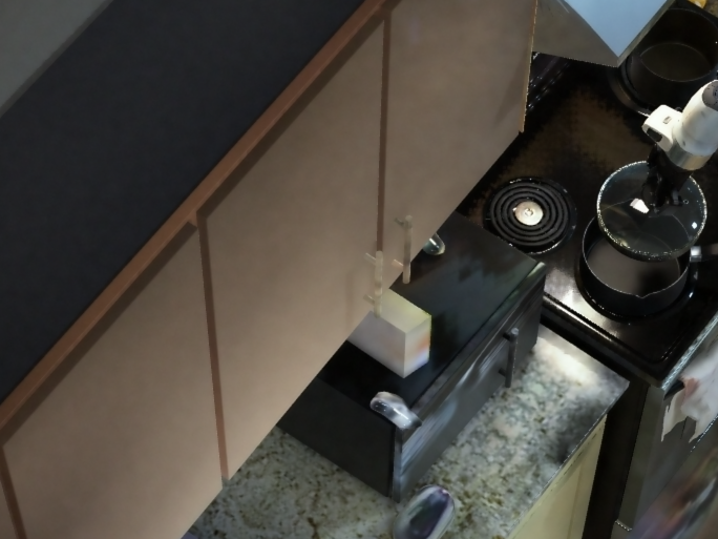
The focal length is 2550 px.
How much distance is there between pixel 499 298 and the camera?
458.4 centimetres

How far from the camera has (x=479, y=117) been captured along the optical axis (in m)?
4.162

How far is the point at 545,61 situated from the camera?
5086 millimetres

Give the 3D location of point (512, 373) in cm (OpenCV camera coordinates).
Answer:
(28.5, 19.2, 472.5)

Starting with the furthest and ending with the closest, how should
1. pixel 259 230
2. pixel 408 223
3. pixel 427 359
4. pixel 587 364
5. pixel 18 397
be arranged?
1. pixel 587 364
2. pixel 427 359
3. pixel 408 223
4. pixel 259 230
5. pixel 18 397

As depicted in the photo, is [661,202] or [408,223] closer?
[408,223]

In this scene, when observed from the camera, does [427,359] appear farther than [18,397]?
Yes

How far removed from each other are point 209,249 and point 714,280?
167.4cm

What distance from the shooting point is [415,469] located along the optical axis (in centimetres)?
464.1

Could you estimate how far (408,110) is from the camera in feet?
12.611

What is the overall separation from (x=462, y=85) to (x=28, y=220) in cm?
89.3

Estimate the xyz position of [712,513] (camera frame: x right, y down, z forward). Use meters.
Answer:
(0.779, 0.537, 5.624)

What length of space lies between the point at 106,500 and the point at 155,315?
36.4 cm

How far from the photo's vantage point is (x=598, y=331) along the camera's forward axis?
189.32 inches

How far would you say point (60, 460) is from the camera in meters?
3.406

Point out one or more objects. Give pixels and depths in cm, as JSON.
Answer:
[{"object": "white towel", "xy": [715, 386], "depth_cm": 492.5}]

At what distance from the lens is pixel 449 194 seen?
13.979ft

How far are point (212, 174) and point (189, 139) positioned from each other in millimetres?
66
